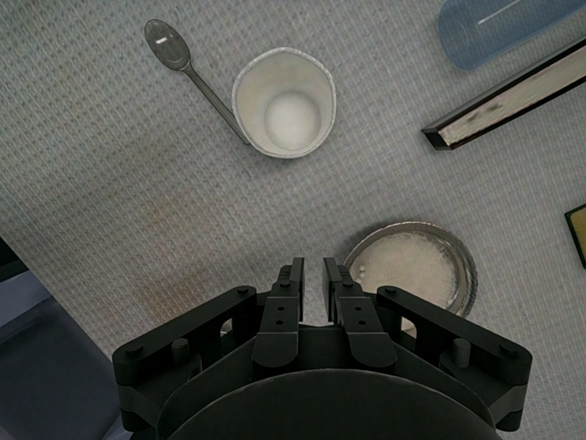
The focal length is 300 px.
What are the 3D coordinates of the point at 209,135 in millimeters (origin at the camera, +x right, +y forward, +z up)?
(-82, 301, 83)

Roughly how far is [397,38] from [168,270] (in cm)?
32.7

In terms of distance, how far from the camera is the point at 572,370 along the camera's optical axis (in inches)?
13.49

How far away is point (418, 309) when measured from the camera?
11.4cm

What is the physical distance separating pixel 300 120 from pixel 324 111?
3.8cm

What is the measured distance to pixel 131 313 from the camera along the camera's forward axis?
13.77 inches

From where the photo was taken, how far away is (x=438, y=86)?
0.281m

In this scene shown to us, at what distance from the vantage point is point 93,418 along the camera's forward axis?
46.9cm

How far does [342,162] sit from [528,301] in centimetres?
26.1

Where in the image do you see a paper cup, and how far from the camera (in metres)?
(295, 120), 0.289 metres

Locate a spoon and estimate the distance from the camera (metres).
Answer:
(171,56), 0.285 metres

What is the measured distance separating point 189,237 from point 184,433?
0.294 metres

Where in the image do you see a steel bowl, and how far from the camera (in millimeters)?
[462, 294], 291 millimeters

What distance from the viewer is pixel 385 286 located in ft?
0.431

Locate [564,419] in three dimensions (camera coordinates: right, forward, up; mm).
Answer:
(336, 358, -247)

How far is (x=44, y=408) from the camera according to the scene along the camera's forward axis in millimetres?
424

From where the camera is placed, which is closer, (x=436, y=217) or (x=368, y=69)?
(x=368, y=69)

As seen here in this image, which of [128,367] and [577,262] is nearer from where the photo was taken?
[128,367]

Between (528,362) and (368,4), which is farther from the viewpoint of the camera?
(368,4)

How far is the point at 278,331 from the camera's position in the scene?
9.4 cm
